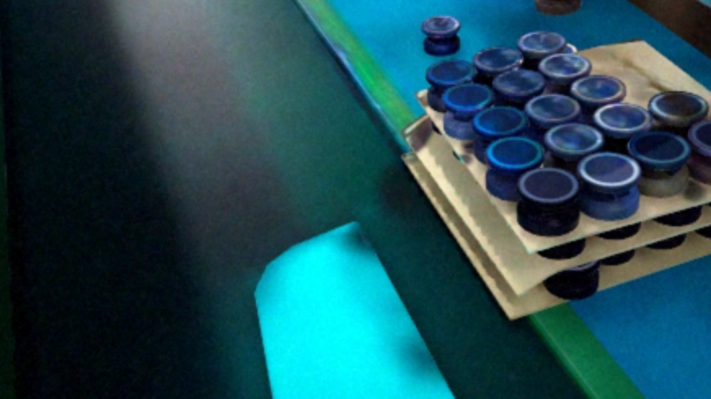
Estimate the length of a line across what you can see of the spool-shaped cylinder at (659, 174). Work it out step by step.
True size ~ 7.1 cm
Endpoints: (659, 132), (659, 198)
Apparent size = 198 - 132 = 66 px
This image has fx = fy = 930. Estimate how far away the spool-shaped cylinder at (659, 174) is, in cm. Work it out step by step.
Depth = focal length * true size / apparent size = 930 * 7.1 / 66 = 100.0 cm
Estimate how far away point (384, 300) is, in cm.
100.7
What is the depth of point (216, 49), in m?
1.590
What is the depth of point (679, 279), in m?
0.982
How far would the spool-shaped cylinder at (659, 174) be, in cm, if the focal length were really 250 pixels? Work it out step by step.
Depth = focal length * true size / apparent size = 250 * 7.1 / 66 = 26.9 cm
